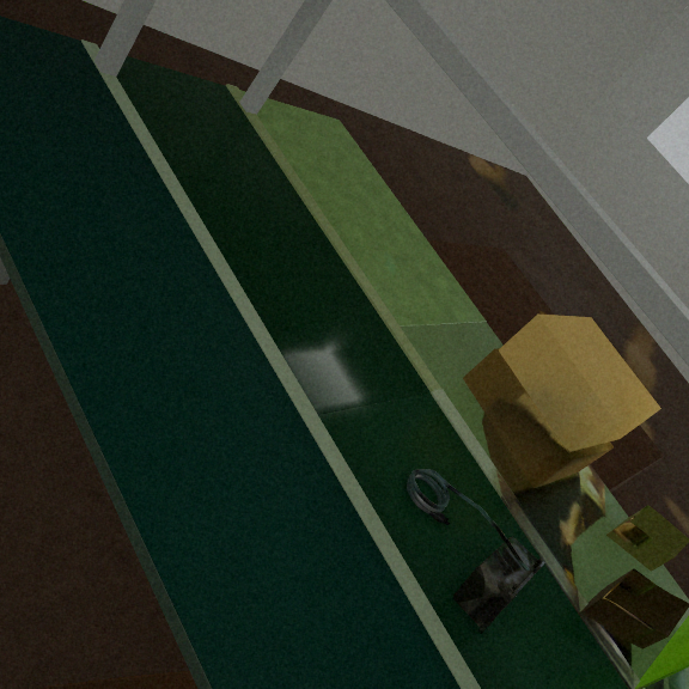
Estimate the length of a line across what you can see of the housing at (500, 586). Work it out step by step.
True size ≈ 8.0 cm
Edge pixels: (478, 566), (514, 599)
Size in the image = √((514 - 478)² + (599 - 566)²) = 49 px
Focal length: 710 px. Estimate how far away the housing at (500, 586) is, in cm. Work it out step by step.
Distance from the camera = focal length × true size / size in the image = 710 × 8.0 / 49 = 115.9 cm
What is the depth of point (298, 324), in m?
1.533
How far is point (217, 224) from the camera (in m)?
1.581
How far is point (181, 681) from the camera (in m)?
1.094
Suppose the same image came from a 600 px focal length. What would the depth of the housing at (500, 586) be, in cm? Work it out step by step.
Distance from the camera = focal length × true size / size in the image = 600 × 8.0 / 49 = 98.0 cm
